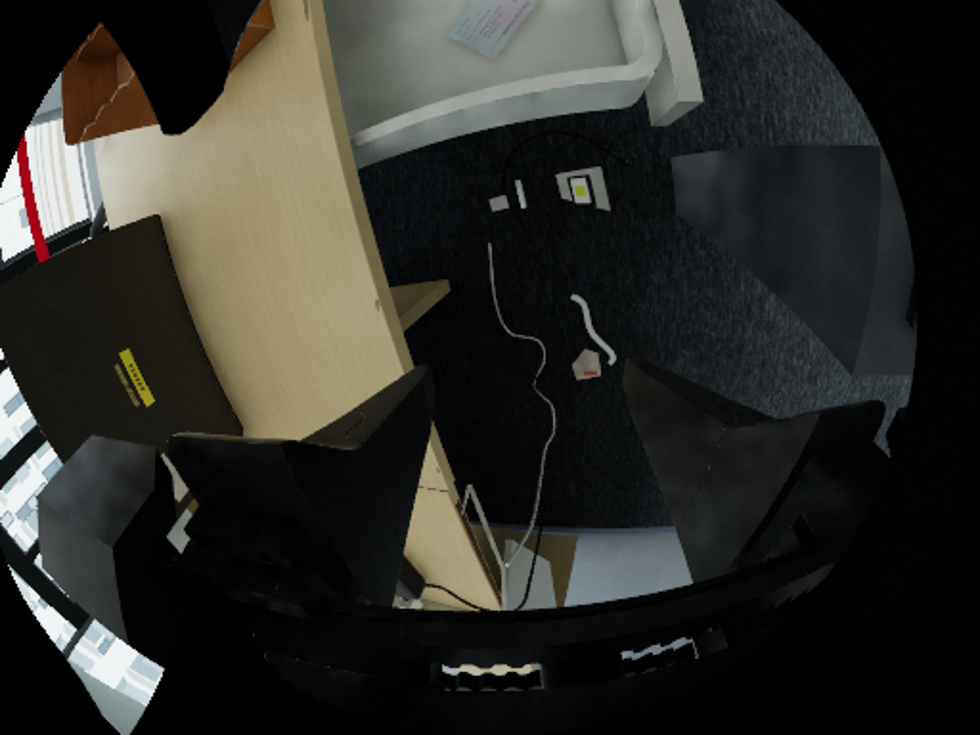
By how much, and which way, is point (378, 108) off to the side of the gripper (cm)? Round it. 13 left
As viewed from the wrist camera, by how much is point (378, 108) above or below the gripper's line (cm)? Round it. 15 up
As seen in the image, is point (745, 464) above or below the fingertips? below
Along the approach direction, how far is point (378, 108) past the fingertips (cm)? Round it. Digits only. 27
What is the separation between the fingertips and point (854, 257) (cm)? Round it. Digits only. 22
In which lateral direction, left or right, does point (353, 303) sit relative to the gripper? left
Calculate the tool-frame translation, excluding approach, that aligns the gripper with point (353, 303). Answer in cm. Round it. 12 left; 2 down
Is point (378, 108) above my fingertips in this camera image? yes
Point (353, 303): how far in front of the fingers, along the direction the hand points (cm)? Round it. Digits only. 14
